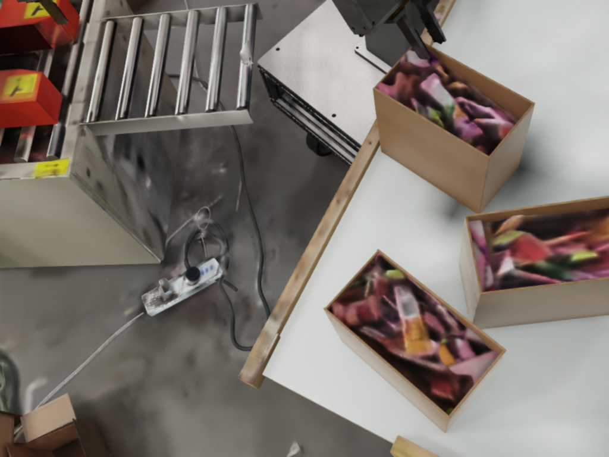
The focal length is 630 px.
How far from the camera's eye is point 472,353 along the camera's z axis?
75.8cm

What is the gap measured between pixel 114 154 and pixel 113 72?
194 millimetres

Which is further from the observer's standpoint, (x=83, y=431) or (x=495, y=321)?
(x=83, y=431)

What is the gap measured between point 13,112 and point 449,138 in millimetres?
921

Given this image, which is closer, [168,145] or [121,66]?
[121,66]

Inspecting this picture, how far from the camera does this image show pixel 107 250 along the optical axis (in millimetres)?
1654

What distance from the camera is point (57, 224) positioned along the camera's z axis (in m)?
1.506

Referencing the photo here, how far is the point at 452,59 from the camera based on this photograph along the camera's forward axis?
2.917ft

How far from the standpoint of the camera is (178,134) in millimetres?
1880

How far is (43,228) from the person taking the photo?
5.027 ft

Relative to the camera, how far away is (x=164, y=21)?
1404mm

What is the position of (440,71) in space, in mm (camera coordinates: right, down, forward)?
(197, -227, 904)

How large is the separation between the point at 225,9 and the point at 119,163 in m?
0.435

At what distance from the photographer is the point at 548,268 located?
777mm

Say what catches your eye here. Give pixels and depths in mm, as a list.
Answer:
- white power strip (201, 279): 1727 mm
- silver roller conveyor (184, 16): 1426 mm

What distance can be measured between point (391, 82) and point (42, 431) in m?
1.214

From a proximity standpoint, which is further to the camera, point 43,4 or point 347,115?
point 347,115

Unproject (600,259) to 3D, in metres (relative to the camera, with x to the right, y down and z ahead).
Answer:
(0.366, 0.039, 0.773)
